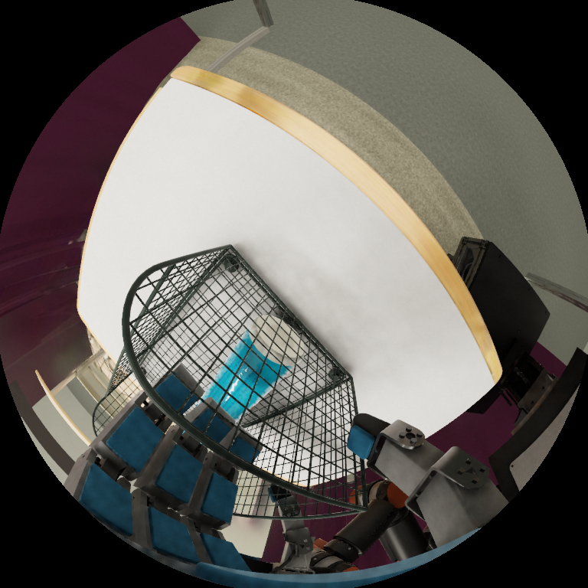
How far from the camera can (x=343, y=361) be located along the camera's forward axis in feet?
0.760

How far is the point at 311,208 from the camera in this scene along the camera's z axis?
183 millimetres

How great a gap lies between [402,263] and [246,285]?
0.536 feet

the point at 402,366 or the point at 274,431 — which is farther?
the point at 274,431

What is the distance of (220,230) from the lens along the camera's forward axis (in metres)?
0.200

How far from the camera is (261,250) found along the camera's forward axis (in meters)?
0.202

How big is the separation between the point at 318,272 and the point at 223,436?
0.539 feet

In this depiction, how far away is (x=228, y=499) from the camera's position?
0.260 ft

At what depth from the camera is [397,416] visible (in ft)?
0.840

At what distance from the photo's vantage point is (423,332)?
0.208 meters

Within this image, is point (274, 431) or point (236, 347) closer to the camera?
point (236, 347)

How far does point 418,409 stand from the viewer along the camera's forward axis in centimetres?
24.8

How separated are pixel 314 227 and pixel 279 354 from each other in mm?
119

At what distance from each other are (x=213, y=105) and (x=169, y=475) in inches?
12.73

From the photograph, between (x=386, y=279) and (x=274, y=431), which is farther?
(x=274, y=431)

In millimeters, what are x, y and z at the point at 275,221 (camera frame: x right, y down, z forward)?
(-18, -70, 191)

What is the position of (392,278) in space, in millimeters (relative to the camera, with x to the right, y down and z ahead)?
(100, -16, 194)
